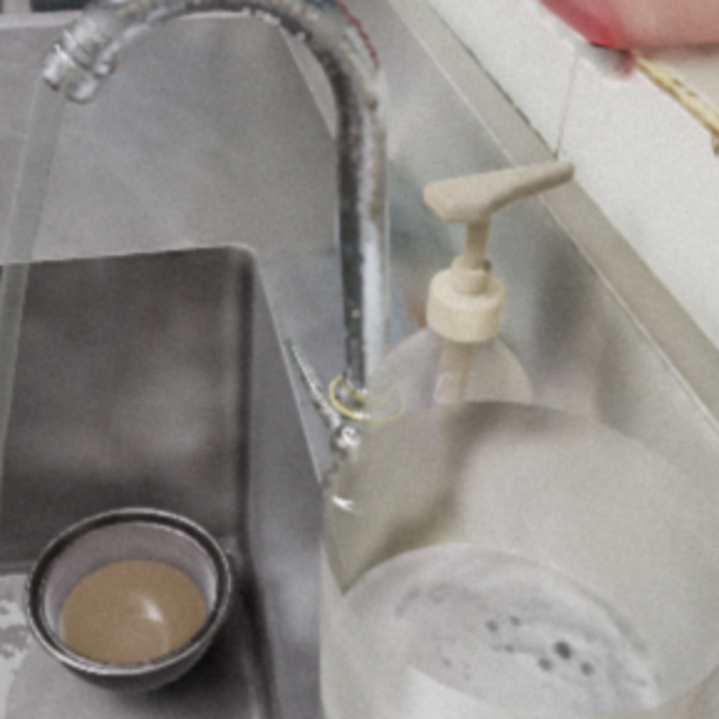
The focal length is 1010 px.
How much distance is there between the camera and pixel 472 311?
41.1 cm

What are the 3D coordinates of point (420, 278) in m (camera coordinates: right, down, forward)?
(0.034, -0.048, 0.610)

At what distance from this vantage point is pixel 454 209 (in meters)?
0.375

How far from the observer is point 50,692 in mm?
819

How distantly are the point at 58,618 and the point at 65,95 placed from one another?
556 mm

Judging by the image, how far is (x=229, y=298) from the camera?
31.08 inches

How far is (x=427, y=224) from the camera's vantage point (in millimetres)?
661

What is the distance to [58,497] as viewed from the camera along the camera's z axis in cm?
87.3

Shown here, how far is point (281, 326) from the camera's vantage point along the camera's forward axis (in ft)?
2.243

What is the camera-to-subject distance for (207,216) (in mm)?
790

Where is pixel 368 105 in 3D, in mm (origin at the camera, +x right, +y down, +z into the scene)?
(2, -103, 411)
